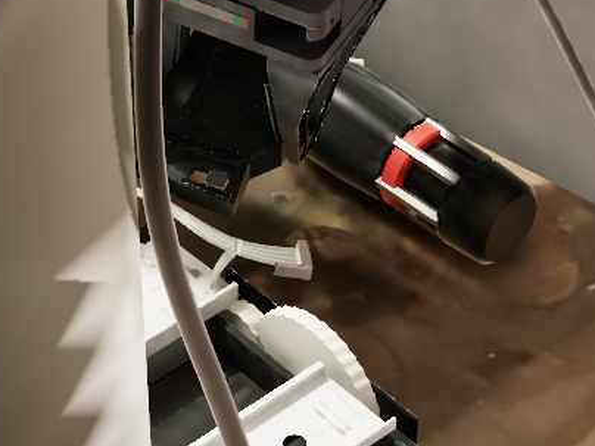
Prompt: whats closer to the camera the spot at (231, 408) or the spot at (495, 277)
1: the spot at (231, 408) 2: the spot at (495, 277)
Response: 1

Prompt: Tell me how far into the scene the spot at (525, 362) sits, measured from the camera.
1: 2.95 meters 2: 1.46 meters
Response: 2

Prompt: the spot at (25, 373) or the spot at (270, 286) nearer to camera
1: the spot at (270, 286) 2: the spot at (25, 373)
Response: 2

Prompt: State how much farther from the camera the spot at (497, 174) is than the spot at (121, 223).
1: 0.29 meters 2: 0.51 meters
Response: 2

Prompt: Please compute the straight-line distance between the spot at (231, 408) and the spot at (525, 362).
1: 0.42 meters 2: 0.63 meters 3: 0.28 meters
Response: 1

Prompt: What's the distance between the spot at (497, 174) and the spot at (121, 223)?
1: 1.12 meters 2: 0.53 meters
Response: 2

